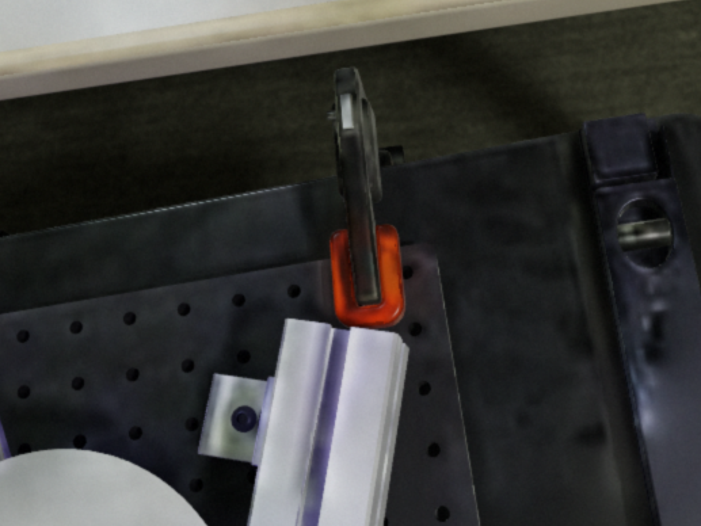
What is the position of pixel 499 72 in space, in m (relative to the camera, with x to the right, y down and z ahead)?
(0.205, -0.262, 1.191)

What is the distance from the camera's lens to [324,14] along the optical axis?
412mm

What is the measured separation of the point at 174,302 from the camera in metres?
0.404

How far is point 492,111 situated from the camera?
1179 mm

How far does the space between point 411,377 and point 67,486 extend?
14.7 centimetres

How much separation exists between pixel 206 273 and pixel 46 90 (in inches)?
5.20

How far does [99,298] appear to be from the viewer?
1.346 feet

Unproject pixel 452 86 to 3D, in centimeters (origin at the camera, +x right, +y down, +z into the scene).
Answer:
(14.0, -24.4, 119.8)

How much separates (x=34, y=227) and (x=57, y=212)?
38mm

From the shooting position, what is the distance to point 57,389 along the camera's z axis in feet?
1.323

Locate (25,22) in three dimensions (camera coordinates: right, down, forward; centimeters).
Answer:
(-16.1, -12.0, 43.8)

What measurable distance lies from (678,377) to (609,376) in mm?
31

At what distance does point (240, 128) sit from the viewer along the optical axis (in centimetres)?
123.6

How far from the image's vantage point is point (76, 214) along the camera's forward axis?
1247mm

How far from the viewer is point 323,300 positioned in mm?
392

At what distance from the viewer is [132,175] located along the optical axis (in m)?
1.247
